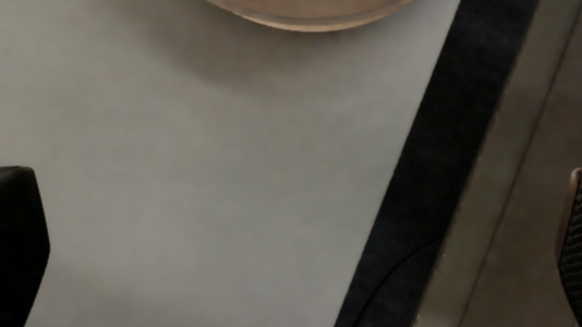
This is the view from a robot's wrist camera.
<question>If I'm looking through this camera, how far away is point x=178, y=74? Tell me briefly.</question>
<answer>Along the camera's viewing axis, point x=178, y=74 is 11.5 inches out.</answer>
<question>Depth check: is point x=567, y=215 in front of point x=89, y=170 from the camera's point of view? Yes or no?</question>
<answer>yes</answer>
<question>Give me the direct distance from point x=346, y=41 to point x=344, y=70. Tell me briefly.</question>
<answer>Taking depth into account, point x=346, y=41 and point x=344, y=70 are 0.5 inches apart.</answer>
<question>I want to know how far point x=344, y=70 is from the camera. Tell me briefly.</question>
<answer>The depth of point x=344, y=70 is 11.3 inches.</answer>
